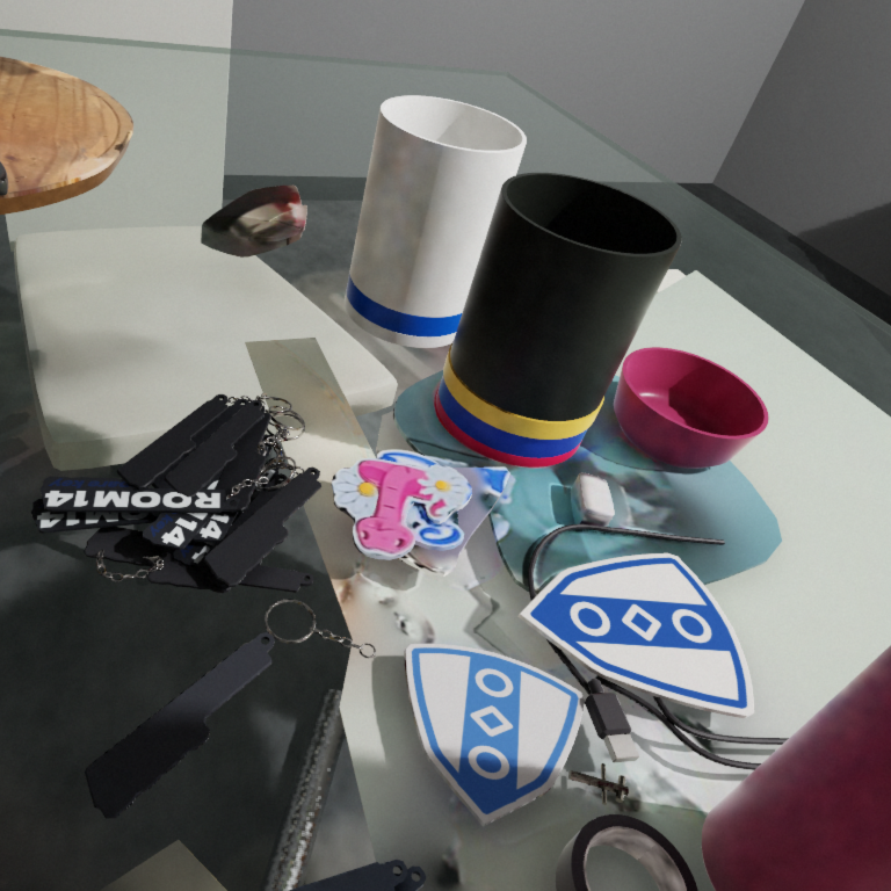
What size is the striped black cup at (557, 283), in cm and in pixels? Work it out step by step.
Real size ≈ 18.1 cm
Endpoints: (475, 451), (606, 184)
Size in pixels = √((606 - 475)² + (451 - 184)²) = 297 px
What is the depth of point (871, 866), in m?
0.23
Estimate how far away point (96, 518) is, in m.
0.37
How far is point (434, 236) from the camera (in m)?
0.49
